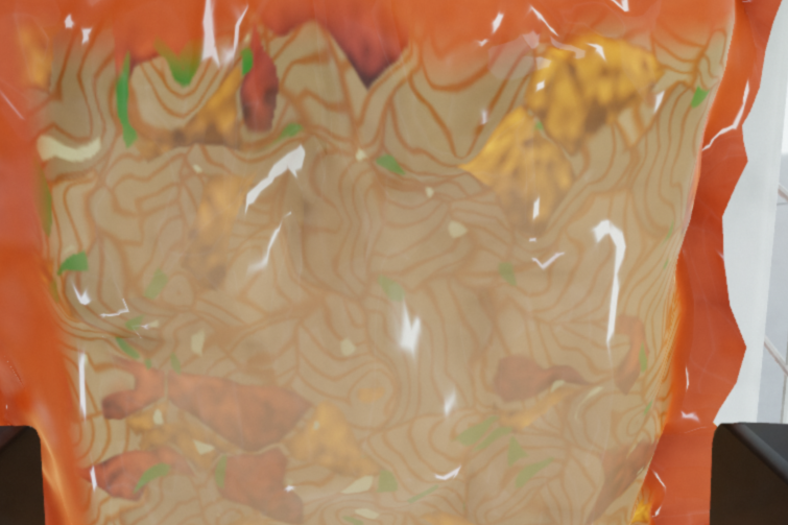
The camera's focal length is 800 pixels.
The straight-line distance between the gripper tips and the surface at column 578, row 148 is fifty-one millimetres.
